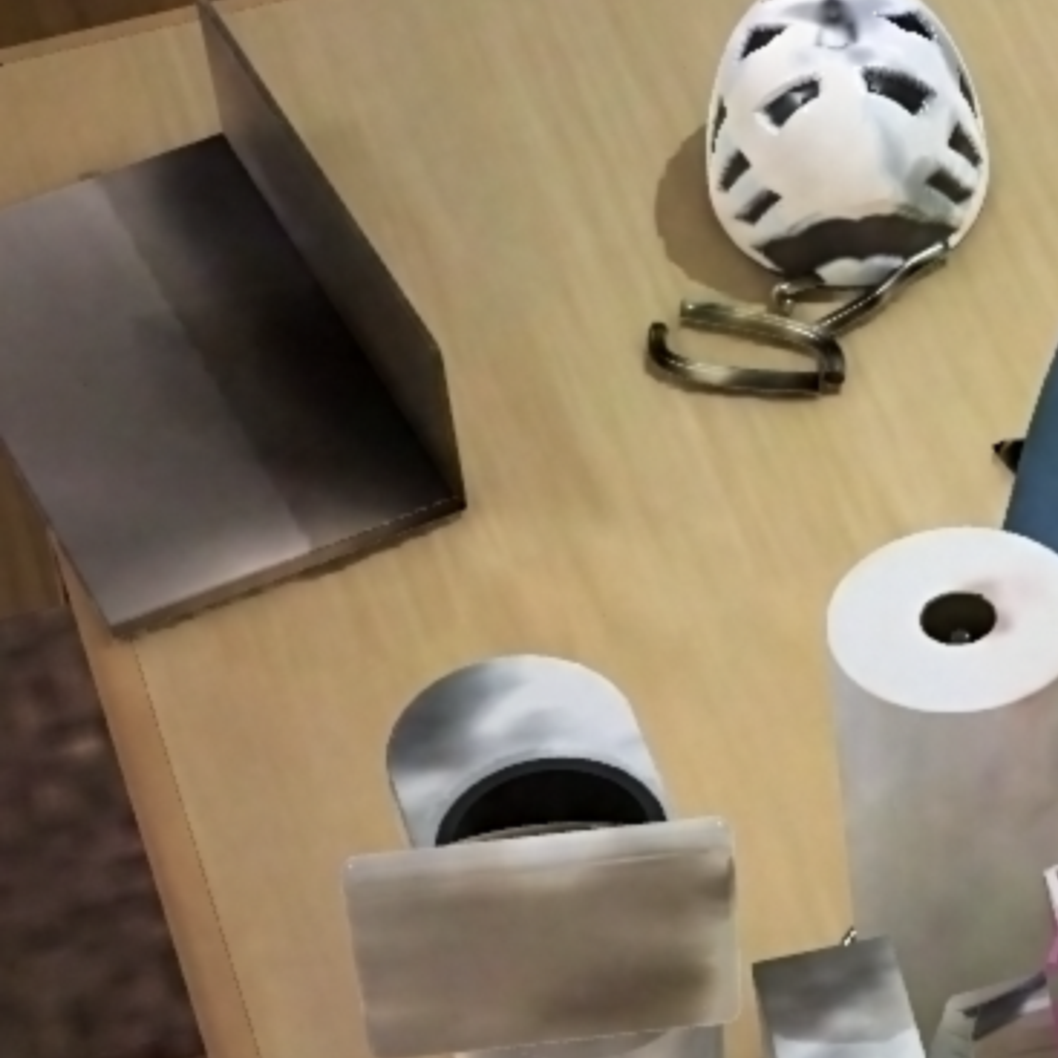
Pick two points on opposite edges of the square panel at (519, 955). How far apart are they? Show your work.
Actual size ≈ 19.5 cm
Edge pixels: (354, 963), (737, 946)
Size in pixels = √((737 - 354)² + (963 - 946)²) = 383 px
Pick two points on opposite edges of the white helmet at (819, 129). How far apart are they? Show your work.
Actual size ≈ 17.1 cm
Edge pixels: (709, 129), (983, 129)
Size in pixels = 983 - 709 = 274 px
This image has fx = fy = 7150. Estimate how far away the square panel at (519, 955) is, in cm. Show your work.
Distance from the camera = focal length · actual size / size in pixels = 7150 · 19.5 / 383 = 364.0 cm
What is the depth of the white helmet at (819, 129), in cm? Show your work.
Distance from the camera = focal length · actual size / size in pixels = 7150 · 17.1 / 274 = 446.2 cm
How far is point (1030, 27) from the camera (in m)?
4.605
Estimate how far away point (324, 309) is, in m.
4.422
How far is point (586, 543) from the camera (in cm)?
428.8
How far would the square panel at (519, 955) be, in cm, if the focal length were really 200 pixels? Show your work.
Distance from the camera = focal length · actual size / size in pixels = 200 · 19.5 / 383 = 10.2 cm
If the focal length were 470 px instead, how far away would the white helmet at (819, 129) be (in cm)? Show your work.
Distance from the camera = focal length · actual size / size in pixels = 470 · 17.1 / 274 = 29.3 cm
